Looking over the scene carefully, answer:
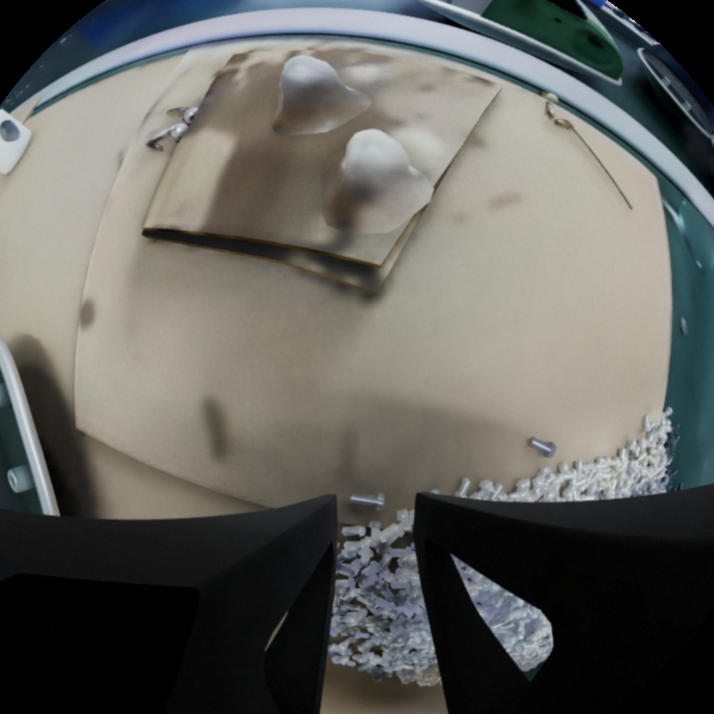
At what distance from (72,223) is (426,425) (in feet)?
0.610

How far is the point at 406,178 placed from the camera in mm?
75

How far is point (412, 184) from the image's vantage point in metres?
0.079

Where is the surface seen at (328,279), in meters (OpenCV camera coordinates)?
(-0.008, -0.023, 0.088)

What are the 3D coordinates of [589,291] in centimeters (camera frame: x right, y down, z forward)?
(8.8, -2.5, 8.8)

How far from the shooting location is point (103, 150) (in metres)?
0.093

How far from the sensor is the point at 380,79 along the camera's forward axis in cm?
8.3

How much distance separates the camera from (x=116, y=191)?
8.9 centimetres

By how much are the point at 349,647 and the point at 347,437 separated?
103 mm

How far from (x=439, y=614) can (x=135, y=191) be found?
0.556ft

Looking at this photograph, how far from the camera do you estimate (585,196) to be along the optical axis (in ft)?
0.292

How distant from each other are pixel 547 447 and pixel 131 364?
0.482 feet

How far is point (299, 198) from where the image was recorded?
0.269ft

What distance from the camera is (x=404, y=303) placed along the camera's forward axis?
0.088 meters
